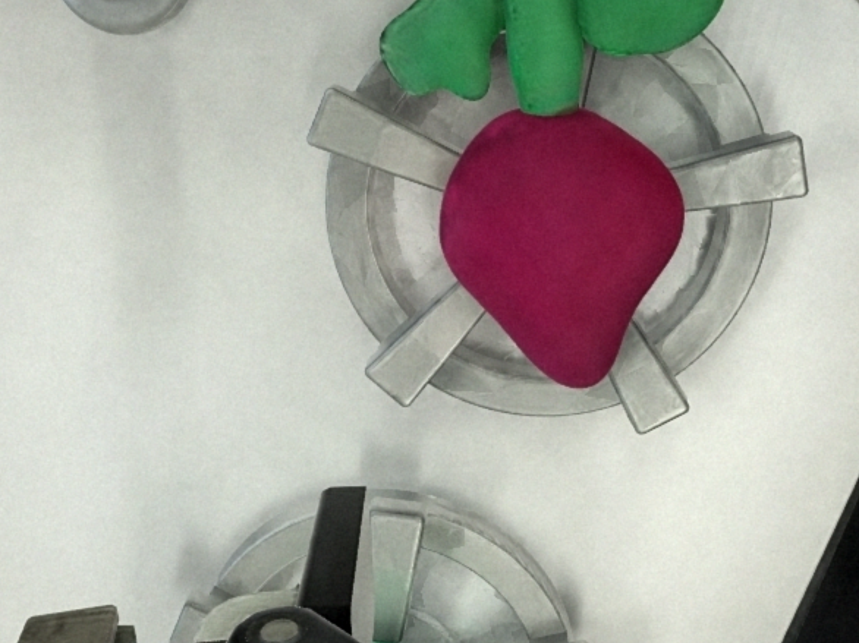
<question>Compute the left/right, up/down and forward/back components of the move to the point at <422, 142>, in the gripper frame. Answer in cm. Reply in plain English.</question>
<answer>It's 3.4 centimetres left, 4.6 centimetres up and 12.2 centimetres forward.</answer>
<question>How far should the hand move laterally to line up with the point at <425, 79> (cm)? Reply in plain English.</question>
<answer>Close to 3.4 centimetres left.</answer>
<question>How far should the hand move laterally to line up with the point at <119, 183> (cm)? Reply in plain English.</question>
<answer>Close to 12.9 centimetres left.</answer>
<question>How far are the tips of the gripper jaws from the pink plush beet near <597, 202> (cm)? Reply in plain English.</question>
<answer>9.1 centimetres.</answer>
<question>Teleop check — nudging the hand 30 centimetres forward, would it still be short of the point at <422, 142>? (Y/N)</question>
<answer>N</answer>
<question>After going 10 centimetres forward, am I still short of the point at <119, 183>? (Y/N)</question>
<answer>Y</answer>
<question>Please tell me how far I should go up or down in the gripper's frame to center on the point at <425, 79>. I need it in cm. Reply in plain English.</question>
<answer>Around 6.4 centimetres up, I think.</answer>
